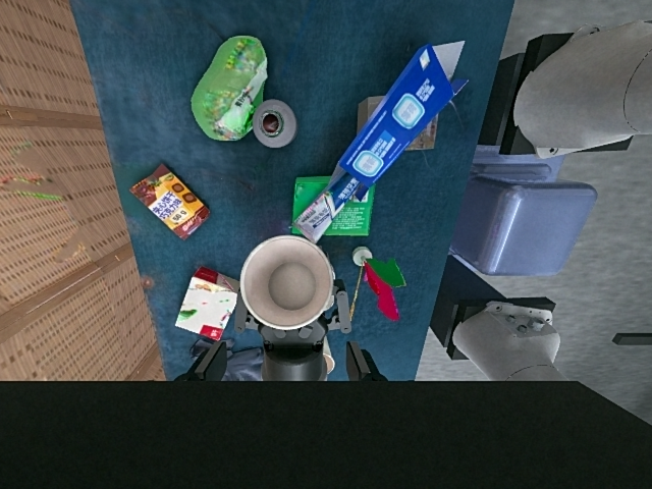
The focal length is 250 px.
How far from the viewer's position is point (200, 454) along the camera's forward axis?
0.065 feet

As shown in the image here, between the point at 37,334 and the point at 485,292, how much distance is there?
1.014 metres

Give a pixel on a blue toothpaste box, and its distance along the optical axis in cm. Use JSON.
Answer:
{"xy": [425, 68], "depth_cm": 32.5}

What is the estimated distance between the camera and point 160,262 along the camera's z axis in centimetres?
51.1

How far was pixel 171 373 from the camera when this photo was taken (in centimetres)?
64.7

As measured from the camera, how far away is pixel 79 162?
59.8 cm

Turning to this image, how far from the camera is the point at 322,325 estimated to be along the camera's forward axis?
284 millimetres

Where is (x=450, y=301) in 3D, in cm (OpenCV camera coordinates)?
(30.1, 14.1, 65.2)

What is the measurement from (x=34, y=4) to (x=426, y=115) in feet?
3.320

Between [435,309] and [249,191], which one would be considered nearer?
[249,191]

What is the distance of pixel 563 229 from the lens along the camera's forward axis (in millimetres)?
553

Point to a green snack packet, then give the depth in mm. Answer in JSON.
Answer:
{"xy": [240, 59], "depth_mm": 353}

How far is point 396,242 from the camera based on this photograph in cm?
55.0

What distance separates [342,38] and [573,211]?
1.781 ft

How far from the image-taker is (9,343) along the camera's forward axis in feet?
1.233

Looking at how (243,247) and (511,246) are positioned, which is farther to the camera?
(511,246)

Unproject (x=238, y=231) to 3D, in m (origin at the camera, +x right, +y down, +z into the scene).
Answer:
(-0.192, -0.027, 0.502)

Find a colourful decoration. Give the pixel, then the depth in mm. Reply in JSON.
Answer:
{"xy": [377, 272], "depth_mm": 460}

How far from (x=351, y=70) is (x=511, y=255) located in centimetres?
49.0

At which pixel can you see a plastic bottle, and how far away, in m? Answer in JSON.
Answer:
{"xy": [266, 121], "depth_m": 0.388}

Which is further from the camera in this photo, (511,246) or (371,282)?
(511,246)
